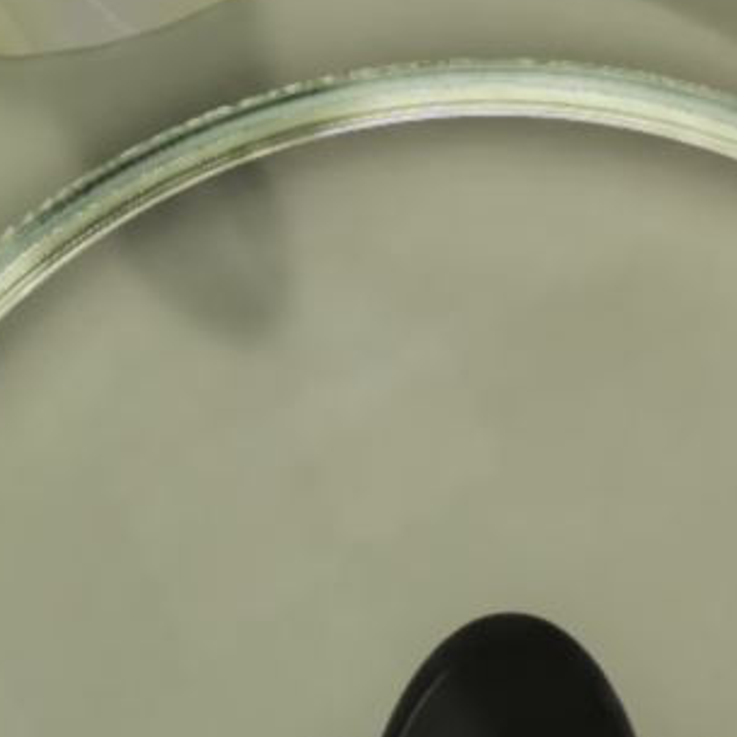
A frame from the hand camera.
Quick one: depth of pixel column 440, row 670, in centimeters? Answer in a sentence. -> Measured from the camera, pixel column 440, row 670 is 16.6 cm away.
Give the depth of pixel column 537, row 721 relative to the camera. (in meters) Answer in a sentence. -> Looking through the camera, pixel column 537, row 721 is about 0.164 m away.
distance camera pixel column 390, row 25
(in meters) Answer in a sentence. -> The z-distance from the camera to pixel column 390, row 25 is 0.247 m.
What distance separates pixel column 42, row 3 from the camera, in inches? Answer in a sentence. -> Seen from the camera, pixel column 42, row 3 lies at a depth of 17.6 in.
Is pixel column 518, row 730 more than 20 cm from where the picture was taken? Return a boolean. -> False
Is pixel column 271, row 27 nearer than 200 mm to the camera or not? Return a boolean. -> False
